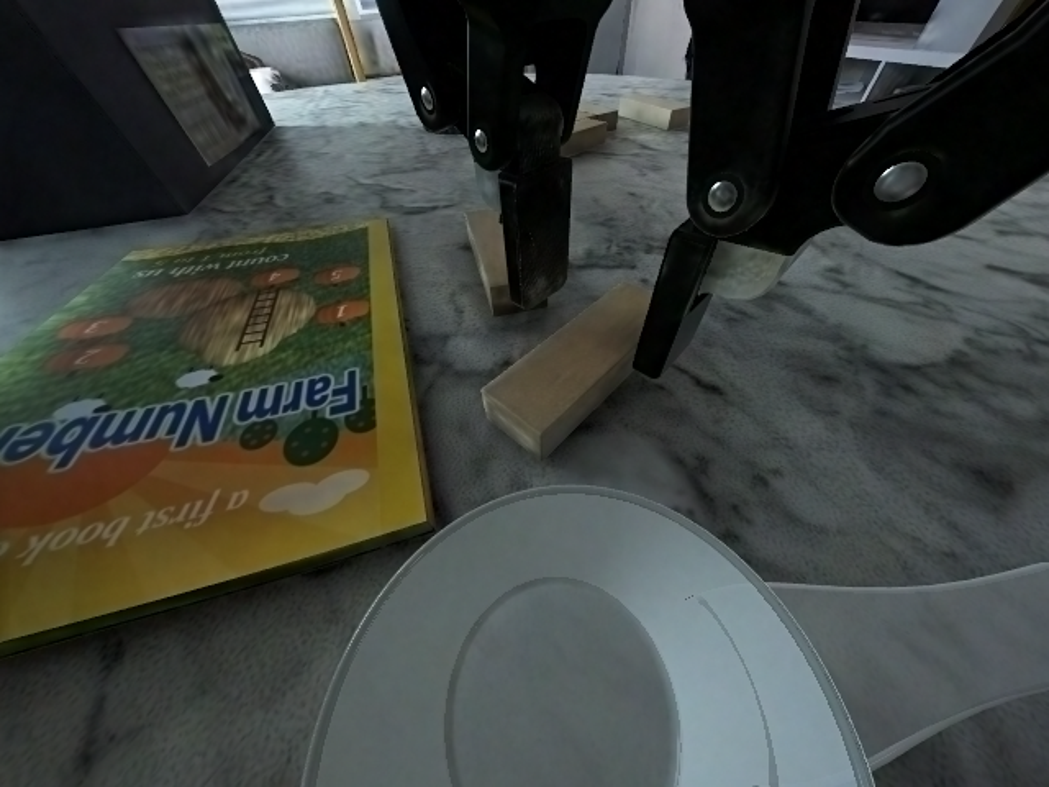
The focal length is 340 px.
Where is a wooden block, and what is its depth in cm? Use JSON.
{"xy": [561, 389], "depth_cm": 9.9}
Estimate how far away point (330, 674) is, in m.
0.07
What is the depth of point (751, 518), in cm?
8.8
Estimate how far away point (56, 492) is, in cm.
8.5
